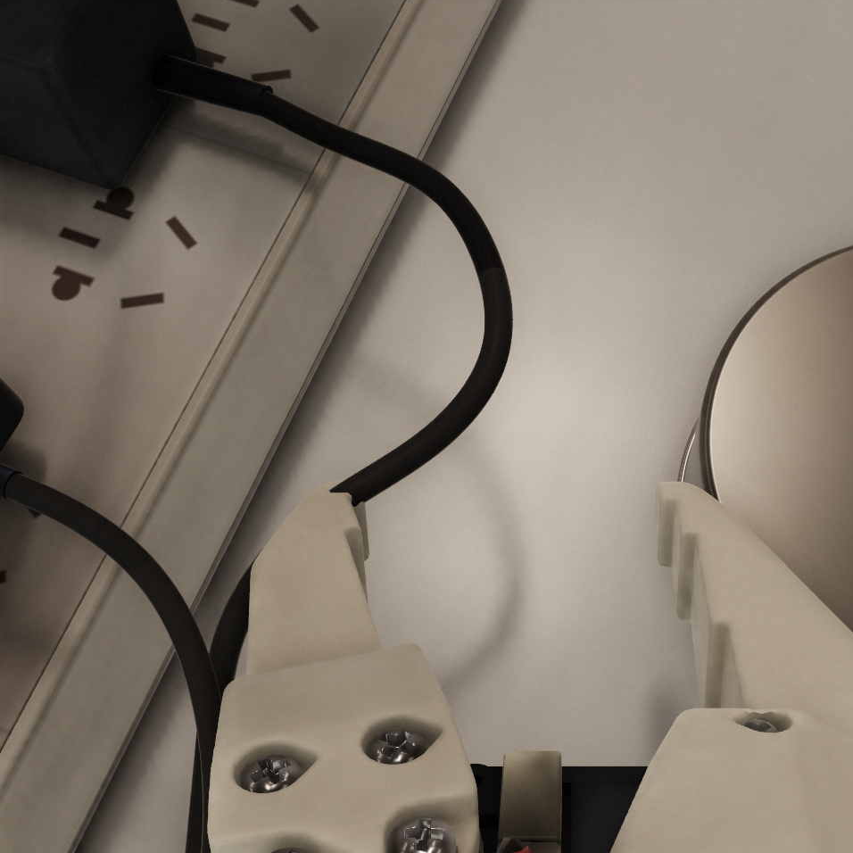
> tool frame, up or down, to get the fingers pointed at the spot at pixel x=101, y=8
Shift up.
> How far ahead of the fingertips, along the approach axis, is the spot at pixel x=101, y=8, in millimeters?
Looks like 35 mm.
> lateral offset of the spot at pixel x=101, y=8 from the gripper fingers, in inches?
2.4 in to the left, approximately.
